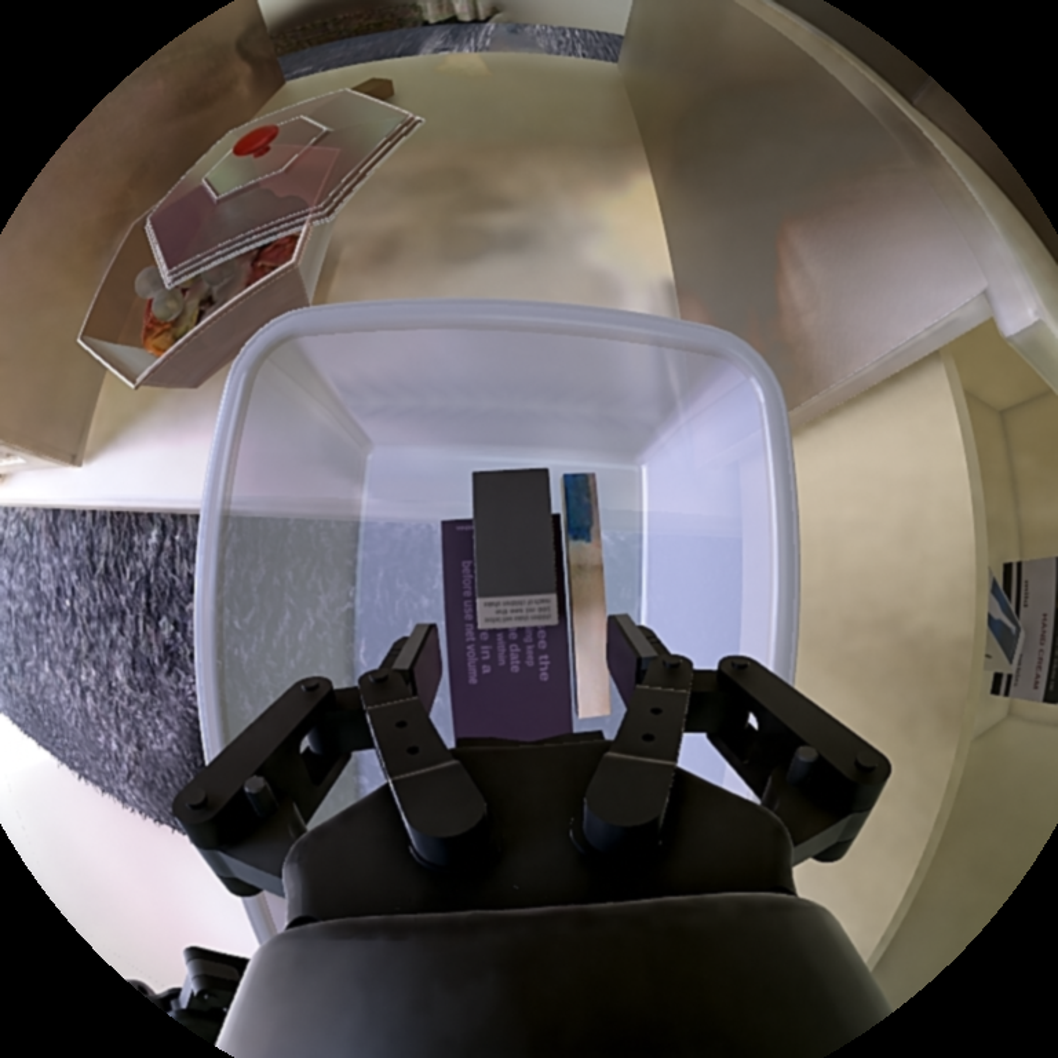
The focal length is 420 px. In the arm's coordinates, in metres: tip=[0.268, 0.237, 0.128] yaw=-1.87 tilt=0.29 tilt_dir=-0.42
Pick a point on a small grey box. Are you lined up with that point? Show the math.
Small grey box: at (526, 584)
Going straight down, the gripper lands at: (517, 625)
Offset right in the image ≈ 0.005 m
Offset up in the image ≈ 0.021 m
Image right, in the arm's axes = (cos(yaw), sin(yaw)) = (cos(-1.87), sin(-1.87)) = (-0.295, -0.956)
Image up, in the arm's axes = (-sin(yaw), cos(yaw)) = (0.956, -0.295)
Move = offset right × image right + offset up × image up = 0.005 × (-0.295, -0.956) + 0.021 × (0.956, -0.295) = (0.019, -0.011) m
Target = tip + move = (0.268, 0.237) + (0.019, -0.011) = (0.287, 0.226) m
Distance to move = √(0.019² + (-0.011)²) = 0.022 m
Lined up (within 0.02 m)? 0.022 ≥ 0.02, so no
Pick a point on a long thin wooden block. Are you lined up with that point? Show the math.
Long thin wooden block: at (593, 675)
Going straight down, the gripper lands at: (517, 625)
Offset right in the image ≈ 0.039 m
Offset up in the image ≈ -0.030 m
Image right, in the arm's axes = (cos(yaw), sin(yaw)) = (cos(-1.87), sin(-1.87)) = (-0.295, -0.956)
Image up, in the arm's axes = (-sin(yaw), cos(yaw)) = (0.956, -0.295)
Move = offset right × image right + offset up × image up = 0.039 × (-0.295, -0.956) + (-0.030) × (0.956, -0.295) = (-0.040, -0.028) m
Target = tip + move = (0.268, 0.237) + (-0.040, -0.028) = (0.228, 0.209) m
Distance to move = √((-0.040)² + (-0.028)²) = 0.049 m
Lined up (within 0.02 m)? 0.049 ≥ 0.02, so no
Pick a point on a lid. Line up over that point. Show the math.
Lid: at (273, 192)
Going straight down, the gripper lands at: (517, 625)
Offset right in the image ≈ -0.152 m
Offset up in the image ≈ 0.274 m
Image right, in the arm's axes = (cos(yaw), sin(yaw)) = (cos(-1.87), sin(-1.87)) = (-0.295, -0.956)
Image up, in the arm's axes = (-sin(yaw), cos(yaw)) = (0.956, -0.295)
Move = offset right × image right + offset up × image up = -0.152 × (-0.295, -0.956) + 0.274 × (0.956, -0.295) = (0.307, 0.064) m
Target = tip + move = (0.268, 0.237) + (0.307, 0.064) = (0.575, 0.301) m
Distance to move = √(0.307² + 0.064²) = 0.314 m
Lined up already (within 0.02 m)? 0.314 ≥ 0.02, so no
